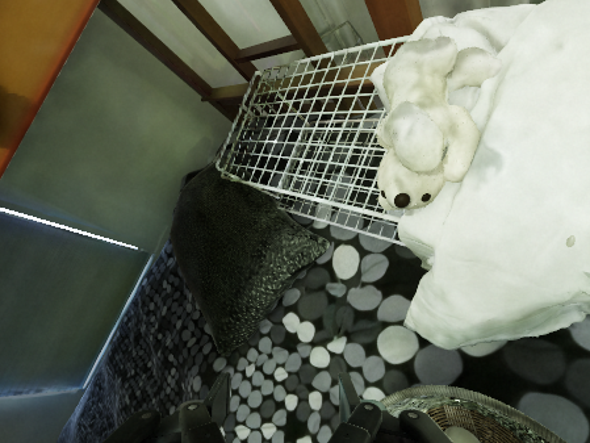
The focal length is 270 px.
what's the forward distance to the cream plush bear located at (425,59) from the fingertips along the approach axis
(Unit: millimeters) About 76 millimeters.
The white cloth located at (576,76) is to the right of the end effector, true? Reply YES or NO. YES.
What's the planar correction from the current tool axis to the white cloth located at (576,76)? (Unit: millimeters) 241 millimeters to the right / 233 millimeters up.
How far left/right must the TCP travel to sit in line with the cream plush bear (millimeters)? 138 millimeters to the right.
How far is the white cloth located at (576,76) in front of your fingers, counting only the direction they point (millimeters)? About 32 millimeters.
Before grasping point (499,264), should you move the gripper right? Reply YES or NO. YES.
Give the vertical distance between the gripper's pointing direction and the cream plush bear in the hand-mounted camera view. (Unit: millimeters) 280 millimeters up.
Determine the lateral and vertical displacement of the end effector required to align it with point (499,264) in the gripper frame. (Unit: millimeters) 198 millimeters to the right / 75 millimeters up.
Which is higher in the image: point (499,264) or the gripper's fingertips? Point (499,264).
